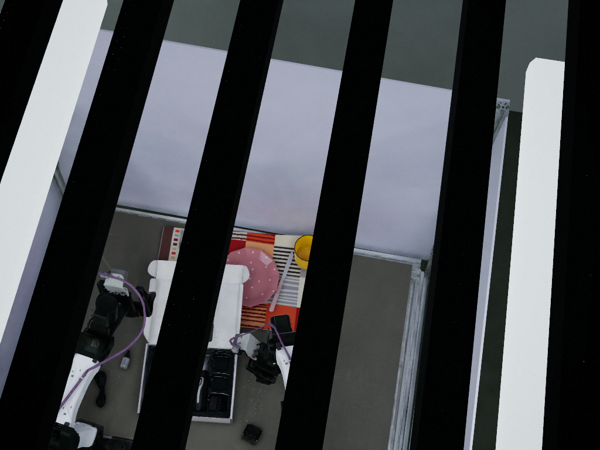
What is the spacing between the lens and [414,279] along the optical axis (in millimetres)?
3021

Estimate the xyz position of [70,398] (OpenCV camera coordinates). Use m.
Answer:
(-0.568, 0.428, 2.327)

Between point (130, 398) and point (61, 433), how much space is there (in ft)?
1.69

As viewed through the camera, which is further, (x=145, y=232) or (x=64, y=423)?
(x=145, y=232)

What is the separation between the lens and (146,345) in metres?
2.80

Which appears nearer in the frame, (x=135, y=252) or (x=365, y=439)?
(x=365, y=439)

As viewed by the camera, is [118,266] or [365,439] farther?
[118,266]

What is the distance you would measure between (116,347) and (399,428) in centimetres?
88.8

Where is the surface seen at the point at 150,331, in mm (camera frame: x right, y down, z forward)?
(-449, 321, 2821)

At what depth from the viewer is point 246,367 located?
8.655 feet

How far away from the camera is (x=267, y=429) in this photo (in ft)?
9.12

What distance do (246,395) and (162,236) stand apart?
1.915 feet

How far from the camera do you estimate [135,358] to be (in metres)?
2.85

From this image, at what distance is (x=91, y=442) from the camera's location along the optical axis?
257.2 centimetres

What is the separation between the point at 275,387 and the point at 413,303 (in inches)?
20.33

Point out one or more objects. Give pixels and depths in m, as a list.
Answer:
- black coiled cable [102,384]: 2.804 m

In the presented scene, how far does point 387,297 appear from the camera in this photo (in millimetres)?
2972

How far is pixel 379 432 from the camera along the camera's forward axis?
2793mm
